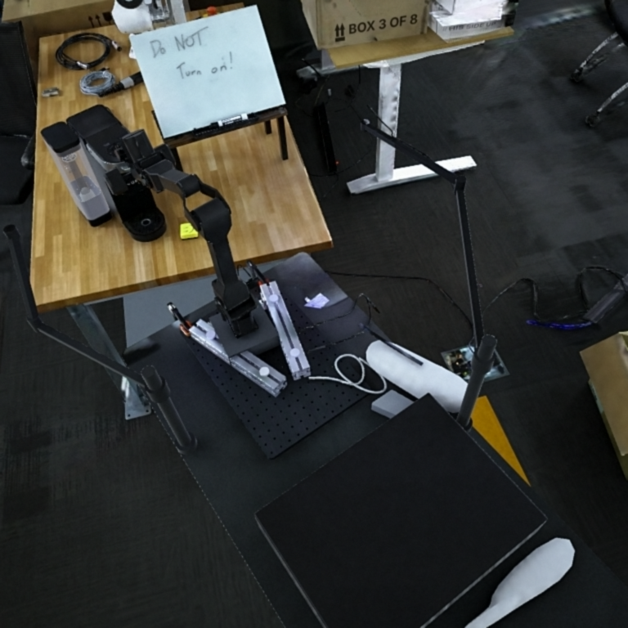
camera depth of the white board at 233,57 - 1.8 m
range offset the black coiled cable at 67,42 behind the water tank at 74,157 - 0.9 m
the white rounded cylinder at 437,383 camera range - 1.4 m
